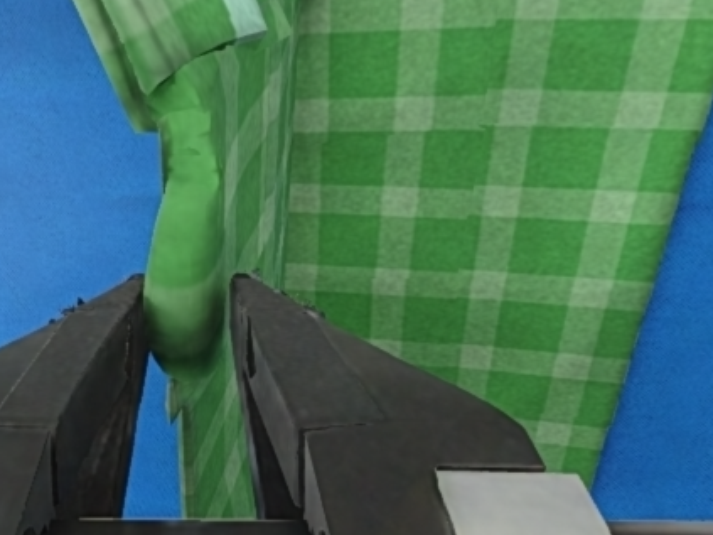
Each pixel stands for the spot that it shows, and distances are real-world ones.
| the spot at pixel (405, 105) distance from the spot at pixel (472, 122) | 2.7 centimeters |
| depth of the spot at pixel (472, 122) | 32.0 centimeters |
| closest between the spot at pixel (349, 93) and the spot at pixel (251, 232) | The spot at pixel (251, 232) |
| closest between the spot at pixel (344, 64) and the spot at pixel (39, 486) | The spot at pixel (39, 486) |
